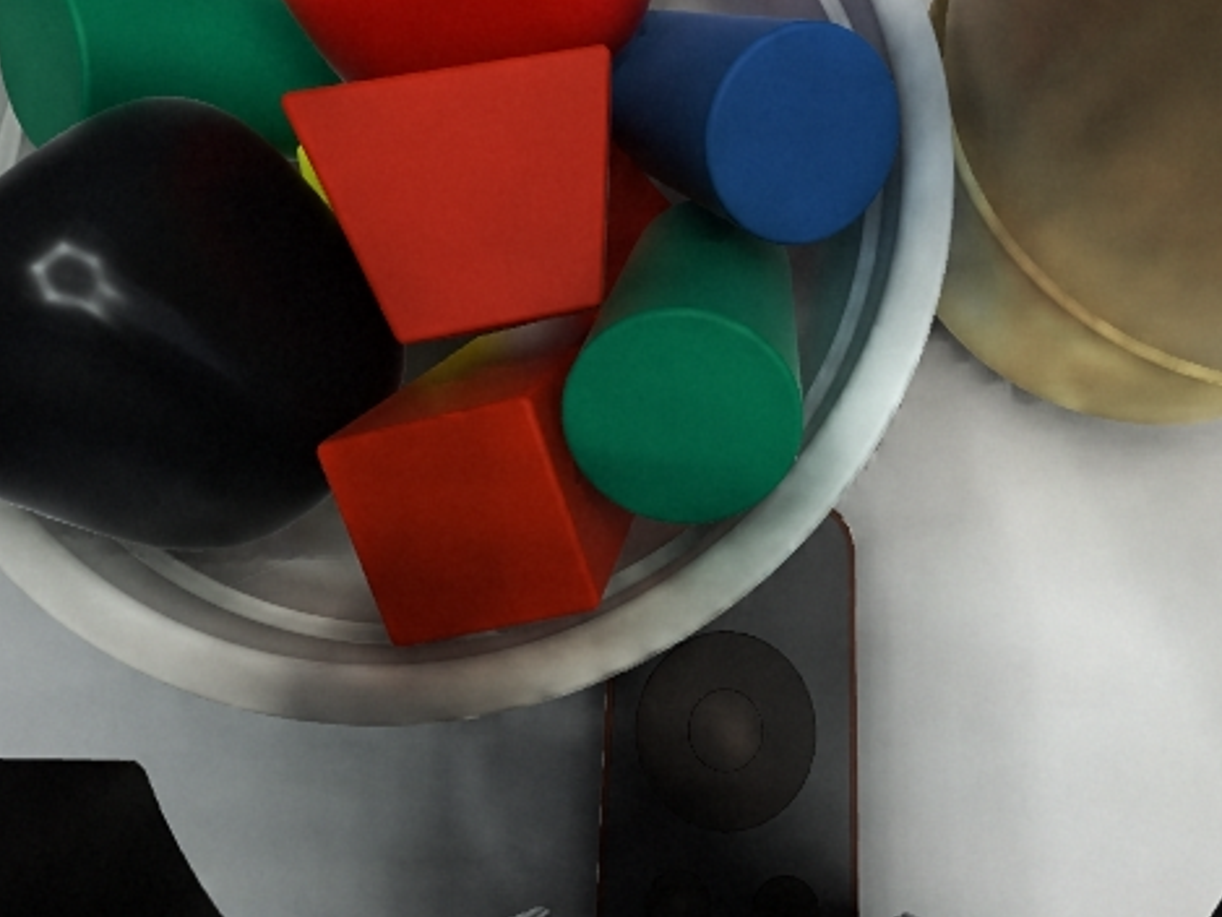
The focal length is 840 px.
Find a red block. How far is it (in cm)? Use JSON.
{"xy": [493, 191], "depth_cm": 10.3}
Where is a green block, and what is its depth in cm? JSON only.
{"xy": [686, 405], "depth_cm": 9.7}
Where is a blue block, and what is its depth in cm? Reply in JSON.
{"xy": [798, 136], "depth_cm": 10.8}
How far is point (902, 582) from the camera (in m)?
0.163
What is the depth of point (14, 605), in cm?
16.6
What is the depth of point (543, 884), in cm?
15.5
